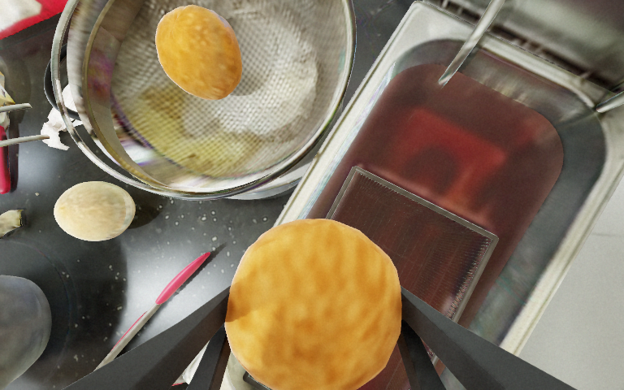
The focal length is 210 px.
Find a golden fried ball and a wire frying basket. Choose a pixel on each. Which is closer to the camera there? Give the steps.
Golden fried ball: pixel (318, 309), depth ~ 7.0 cm
Wire frying basket: pixel (376, 179), depth ~ 16.5 cm
Depths: 7.0 < 16.5
Closer: golden fried ball
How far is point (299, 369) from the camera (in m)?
0.069
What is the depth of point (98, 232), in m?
0.253
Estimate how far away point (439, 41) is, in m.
0.158
